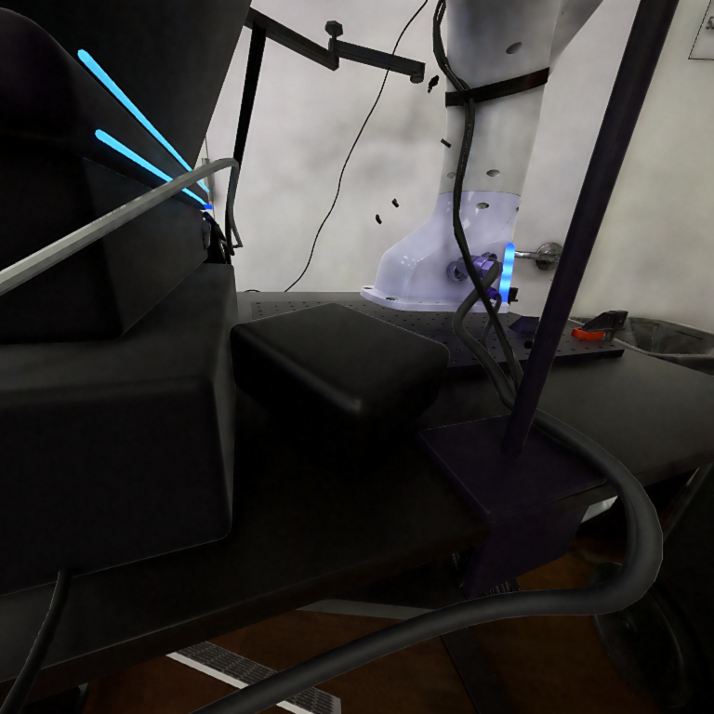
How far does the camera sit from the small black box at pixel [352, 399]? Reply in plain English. Depth: 13.2 cm.
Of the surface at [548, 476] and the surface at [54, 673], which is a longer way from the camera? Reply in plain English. The surface at [548, 476] is the more distant one.
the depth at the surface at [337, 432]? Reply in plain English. That's 14.1 cm.
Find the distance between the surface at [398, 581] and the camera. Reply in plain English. That's 23.3 cm.
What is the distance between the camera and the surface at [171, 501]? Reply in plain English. It's about 10.5 cm away.
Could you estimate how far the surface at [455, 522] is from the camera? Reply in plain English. Approximately 13.8 cm.
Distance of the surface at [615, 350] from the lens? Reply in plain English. The camera is 36.8 cm from the surface at [615, 350].
